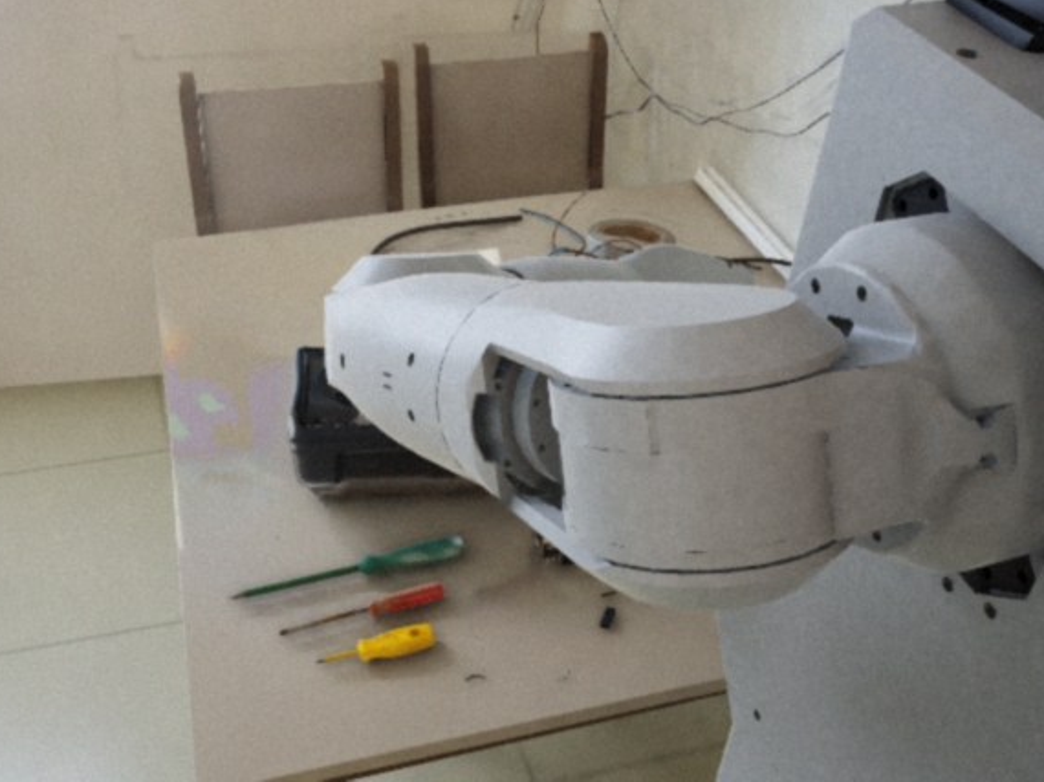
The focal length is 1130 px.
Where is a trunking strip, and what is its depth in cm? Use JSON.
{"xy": [720, 185], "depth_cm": 176.9}
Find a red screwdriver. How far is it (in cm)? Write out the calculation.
Pixel: (405, 596)
Endpoints: (279, 633), (444, 588)
Span in pixels = √((444 − 279)² + (633 − 588)²) = 171 px
Physical span ≈ 16.8 cm
Depth = focal length × physical span / span in pixels = 1130 × 16.8 / 171 = 111.0 cm
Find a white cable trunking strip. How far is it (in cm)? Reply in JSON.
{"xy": [755, 237], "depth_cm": 166.1}
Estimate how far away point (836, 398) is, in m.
0.424
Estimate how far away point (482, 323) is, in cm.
55.0
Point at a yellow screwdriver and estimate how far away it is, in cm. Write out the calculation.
Pixel: (365, 649)
Endpoints: (316, 662), (433, 633)
Span in pixels = √((433 − 316)² + (662 − 633)²) = 121 px
Physical span ≈ 11.4 cm
Depth = focal length × physical span / span in pixels = 1130 × 11.4 / 121 = 106.5 cm
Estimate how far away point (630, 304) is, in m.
0.482
